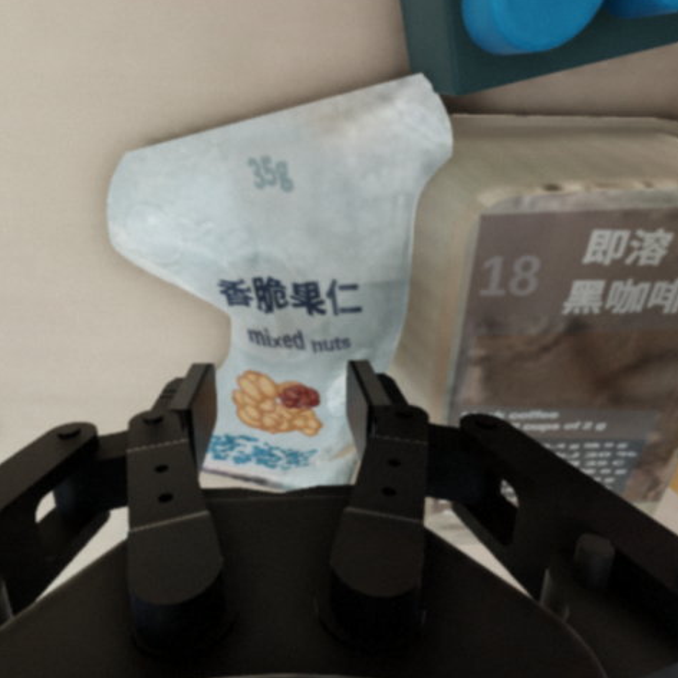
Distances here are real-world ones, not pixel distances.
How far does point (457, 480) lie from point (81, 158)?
0.161 metres

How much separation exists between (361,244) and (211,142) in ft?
0.192

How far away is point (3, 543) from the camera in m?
0.078

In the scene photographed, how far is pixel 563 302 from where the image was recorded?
142 mm

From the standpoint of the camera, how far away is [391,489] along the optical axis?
81mm

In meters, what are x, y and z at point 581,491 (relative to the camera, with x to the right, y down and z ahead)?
(0.045, 0.029, 0.091)

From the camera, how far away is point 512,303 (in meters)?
0.140

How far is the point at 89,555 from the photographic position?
26.1 cm

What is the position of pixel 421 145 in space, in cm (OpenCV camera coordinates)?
(2.5, -5.9, 14.3)

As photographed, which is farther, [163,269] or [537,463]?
[163,269]

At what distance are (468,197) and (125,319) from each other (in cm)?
14.3

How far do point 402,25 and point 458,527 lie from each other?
0.183 metres

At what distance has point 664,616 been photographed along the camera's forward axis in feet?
0.234

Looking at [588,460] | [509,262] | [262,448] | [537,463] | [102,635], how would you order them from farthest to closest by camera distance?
[262,448]
[588,460]
[509,262]
[537,463]
[102,635]

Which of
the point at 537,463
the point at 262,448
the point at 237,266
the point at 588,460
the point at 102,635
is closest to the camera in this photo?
the point at 102,635

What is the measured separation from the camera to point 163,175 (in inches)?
5.81

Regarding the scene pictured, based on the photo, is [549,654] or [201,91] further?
[201,91]

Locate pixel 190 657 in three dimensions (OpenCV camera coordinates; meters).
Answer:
(-0.018, 0.039, 0.055)

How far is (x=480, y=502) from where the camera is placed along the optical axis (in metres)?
0.114

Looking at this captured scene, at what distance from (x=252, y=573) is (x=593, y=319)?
0.411 feet

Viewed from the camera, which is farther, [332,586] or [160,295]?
[160,295]

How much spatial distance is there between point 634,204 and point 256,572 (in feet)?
0.425

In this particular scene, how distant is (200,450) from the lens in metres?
0.129
